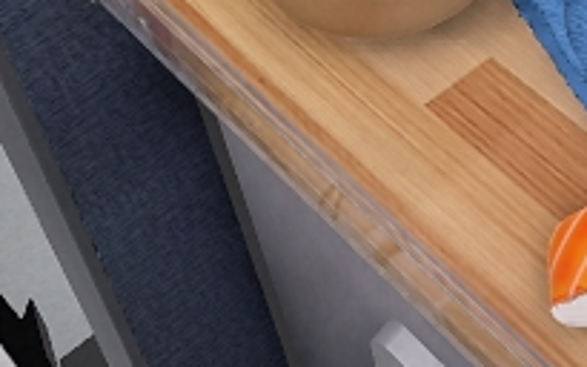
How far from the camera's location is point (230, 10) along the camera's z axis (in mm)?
501

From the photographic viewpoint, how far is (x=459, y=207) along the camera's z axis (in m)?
0.429

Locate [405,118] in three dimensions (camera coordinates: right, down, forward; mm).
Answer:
(38, -22, 456)

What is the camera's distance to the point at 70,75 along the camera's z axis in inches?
23.48

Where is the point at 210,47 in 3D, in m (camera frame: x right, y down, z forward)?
(-0.030, -0.049, 0.490)

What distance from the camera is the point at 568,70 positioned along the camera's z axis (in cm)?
45.5

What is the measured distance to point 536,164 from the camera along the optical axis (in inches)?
17.14

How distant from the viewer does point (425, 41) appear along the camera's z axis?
477 millimetres

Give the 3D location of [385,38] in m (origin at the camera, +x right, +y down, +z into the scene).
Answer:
(0.033, -0.052, 0.481)

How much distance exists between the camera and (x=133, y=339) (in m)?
0.736

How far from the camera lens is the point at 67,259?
708 millimetres

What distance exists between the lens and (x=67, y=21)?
1.893 feet
